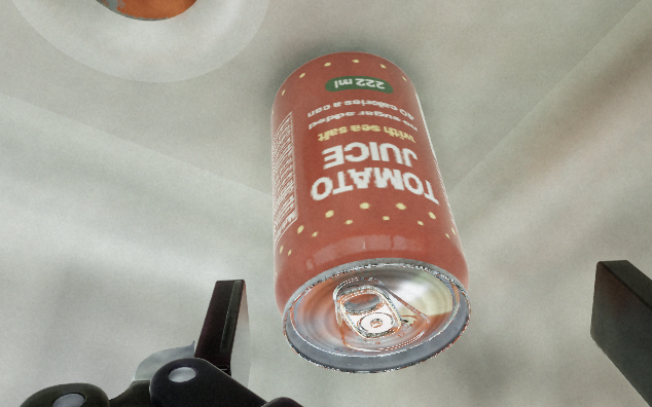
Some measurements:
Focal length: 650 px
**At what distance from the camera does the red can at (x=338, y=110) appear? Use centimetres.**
20.7

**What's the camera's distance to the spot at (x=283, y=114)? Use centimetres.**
22.5

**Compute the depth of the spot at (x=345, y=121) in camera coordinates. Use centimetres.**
20.3

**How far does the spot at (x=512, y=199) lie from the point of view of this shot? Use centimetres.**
29.1

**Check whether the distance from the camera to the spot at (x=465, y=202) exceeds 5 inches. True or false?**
True.

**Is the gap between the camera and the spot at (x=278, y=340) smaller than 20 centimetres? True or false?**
False.

